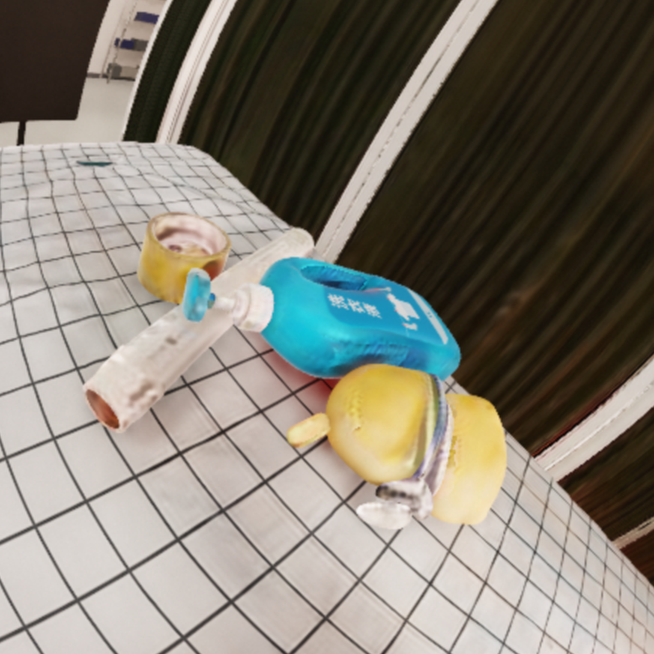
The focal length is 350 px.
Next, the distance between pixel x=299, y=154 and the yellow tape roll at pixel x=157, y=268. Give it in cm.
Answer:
40.1cm
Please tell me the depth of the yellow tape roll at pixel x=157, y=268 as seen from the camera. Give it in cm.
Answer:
28.8cm
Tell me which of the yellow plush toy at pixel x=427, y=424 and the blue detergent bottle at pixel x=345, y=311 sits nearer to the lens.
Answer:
the yellow plush toy
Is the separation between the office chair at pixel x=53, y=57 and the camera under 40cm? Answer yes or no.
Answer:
no
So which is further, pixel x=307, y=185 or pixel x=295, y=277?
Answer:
pixel x=307, y=185
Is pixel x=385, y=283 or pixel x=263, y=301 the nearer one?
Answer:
pixel x=263, y=301
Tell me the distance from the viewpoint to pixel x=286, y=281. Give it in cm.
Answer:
28.2cm
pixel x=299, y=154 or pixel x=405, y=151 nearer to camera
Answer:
pixel x=405, y=151
